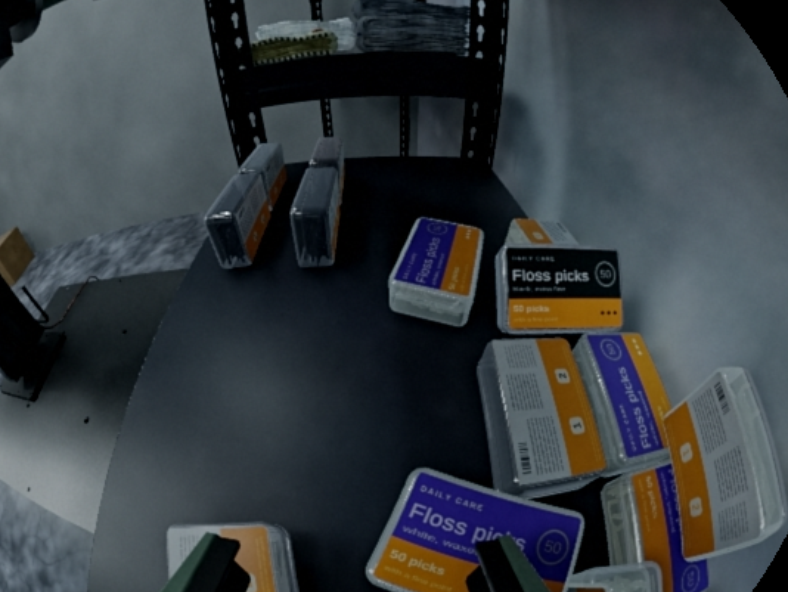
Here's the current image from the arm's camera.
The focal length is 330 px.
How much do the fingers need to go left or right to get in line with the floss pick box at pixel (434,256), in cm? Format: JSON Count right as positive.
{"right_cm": 5.1}
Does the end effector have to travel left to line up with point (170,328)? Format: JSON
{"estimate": true}
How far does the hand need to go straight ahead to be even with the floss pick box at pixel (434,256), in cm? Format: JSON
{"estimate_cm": 14.3}
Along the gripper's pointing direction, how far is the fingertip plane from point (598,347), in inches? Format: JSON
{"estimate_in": 3.0}
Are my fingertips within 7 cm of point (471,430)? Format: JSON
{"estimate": false}
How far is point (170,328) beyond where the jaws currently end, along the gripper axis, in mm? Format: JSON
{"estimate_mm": 144}
